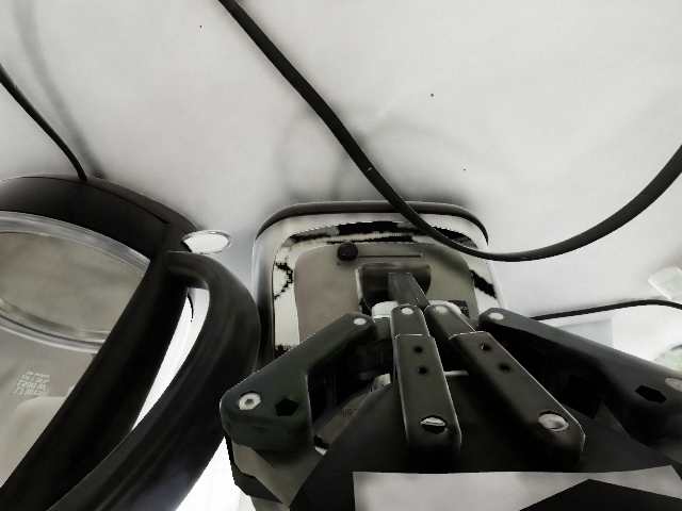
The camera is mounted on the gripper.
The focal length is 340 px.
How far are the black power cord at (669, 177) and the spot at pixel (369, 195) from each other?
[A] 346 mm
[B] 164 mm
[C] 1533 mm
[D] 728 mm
B
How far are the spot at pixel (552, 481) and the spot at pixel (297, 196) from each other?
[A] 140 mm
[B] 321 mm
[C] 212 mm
C
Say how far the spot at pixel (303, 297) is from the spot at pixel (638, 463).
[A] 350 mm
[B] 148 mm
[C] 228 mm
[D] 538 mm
B
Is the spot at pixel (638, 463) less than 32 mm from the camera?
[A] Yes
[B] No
B
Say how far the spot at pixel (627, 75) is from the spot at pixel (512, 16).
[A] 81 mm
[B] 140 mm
A
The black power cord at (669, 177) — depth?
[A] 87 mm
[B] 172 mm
B
